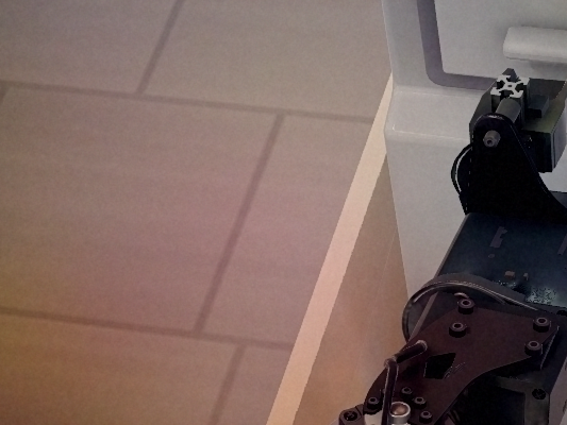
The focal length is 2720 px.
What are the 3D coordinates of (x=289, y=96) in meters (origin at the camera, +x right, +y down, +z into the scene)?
(0.007, -0.120, 2.793)

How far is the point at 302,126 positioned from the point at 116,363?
34.6 cm

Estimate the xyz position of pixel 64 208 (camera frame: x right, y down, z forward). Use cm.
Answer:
(-22.0, -0.4, 272.4)

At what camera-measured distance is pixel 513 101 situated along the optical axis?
32.91 inches

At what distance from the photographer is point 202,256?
2654 millimetres

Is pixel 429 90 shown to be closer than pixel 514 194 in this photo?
No

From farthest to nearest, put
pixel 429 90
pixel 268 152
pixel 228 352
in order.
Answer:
1. pixel 268 152
2. pixel 228 352
3. pixel 429 90

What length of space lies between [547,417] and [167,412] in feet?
5.75

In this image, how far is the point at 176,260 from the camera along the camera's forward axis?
2.65 m

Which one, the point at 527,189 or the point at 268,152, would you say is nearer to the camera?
the point at 527,189

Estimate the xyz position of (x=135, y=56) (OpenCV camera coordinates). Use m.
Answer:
(-0.156, -0.164, 2.866)

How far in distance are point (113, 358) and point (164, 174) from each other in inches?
9.55

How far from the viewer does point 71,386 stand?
256.1 cm

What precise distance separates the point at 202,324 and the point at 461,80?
5.422 ft

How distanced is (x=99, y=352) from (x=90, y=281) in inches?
3.70

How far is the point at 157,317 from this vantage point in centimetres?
260.7

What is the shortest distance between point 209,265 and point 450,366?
6.111 ft

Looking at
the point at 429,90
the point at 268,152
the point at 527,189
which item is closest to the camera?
the point at 527,189

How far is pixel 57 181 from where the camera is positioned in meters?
2.75

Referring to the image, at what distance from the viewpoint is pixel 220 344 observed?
2.57 m

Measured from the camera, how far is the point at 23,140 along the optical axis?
2800mm

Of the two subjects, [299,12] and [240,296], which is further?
[299,12]

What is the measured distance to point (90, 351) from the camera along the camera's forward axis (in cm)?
258.8
